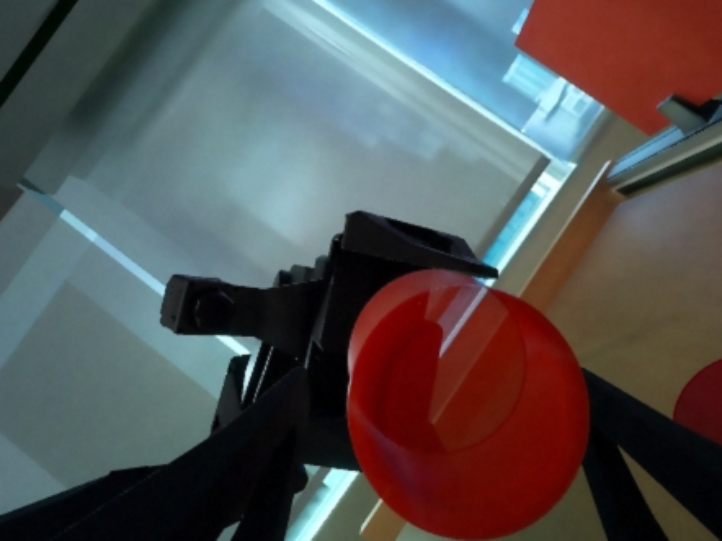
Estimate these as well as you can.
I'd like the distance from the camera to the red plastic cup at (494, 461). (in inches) Approx. 3.4 in
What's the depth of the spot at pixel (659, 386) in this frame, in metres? Approx. 0.399 m
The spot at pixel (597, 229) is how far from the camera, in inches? Approx. 32.7 in
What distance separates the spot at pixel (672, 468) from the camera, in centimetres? Approx. 6.7 cm
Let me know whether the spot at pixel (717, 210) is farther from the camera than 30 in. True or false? False
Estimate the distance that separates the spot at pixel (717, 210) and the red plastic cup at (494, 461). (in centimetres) Approx. 61.3 cm
